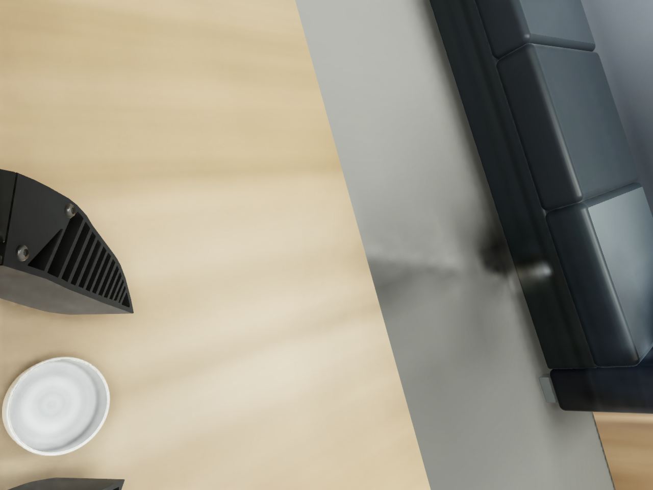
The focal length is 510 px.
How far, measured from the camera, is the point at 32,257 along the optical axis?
0.123 metres

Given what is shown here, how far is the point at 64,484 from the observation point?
0.152 meters

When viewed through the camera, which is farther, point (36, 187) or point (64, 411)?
point (64, 411)

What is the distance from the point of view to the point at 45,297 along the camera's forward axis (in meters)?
0.147

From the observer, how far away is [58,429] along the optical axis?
17.9cm

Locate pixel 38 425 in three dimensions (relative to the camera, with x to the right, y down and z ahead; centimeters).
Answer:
(-9.9, 6.2, 17.6)

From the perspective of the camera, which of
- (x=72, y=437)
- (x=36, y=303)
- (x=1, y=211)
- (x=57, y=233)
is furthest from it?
(x=72, y=437)

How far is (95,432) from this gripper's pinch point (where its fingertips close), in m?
0.015

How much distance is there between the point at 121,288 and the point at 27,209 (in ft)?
0.157

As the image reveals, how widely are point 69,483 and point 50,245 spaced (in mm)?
74

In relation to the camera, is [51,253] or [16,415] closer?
[51,253]

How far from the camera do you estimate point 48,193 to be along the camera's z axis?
12.9 cm

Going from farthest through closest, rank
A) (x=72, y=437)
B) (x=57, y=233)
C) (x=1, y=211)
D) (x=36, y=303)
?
(x=72, y=437)
(x=36, y=303)
(x=57, y=233)
(x=1, y=211)

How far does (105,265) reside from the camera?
0.156 meters

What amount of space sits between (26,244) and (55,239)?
12 mm

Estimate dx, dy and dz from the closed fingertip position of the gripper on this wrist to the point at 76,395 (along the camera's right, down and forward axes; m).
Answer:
(-0.014, 0.005, 0.015)

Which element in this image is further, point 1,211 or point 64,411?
point 64,411

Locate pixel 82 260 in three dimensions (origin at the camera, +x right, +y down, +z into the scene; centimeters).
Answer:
(-6.9, 0.4, 14.5)

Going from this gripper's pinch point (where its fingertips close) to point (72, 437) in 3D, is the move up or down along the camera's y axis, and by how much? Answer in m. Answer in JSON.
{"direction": "down", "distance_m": 0.019}

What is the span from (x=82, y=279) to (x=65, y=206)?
0.022 m

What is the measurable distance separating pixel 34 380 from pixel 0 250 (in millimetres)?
84

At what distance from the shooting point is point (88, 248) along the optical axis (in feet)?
0.484

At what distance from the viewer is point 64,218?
0.445 feet

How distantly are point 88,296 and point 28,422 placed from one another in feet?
0.209

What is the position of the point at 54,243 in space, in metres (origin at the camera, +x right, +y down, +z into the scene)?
(-0.070, 0.000, 0.132)

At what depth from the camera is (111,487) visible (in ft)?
0.493
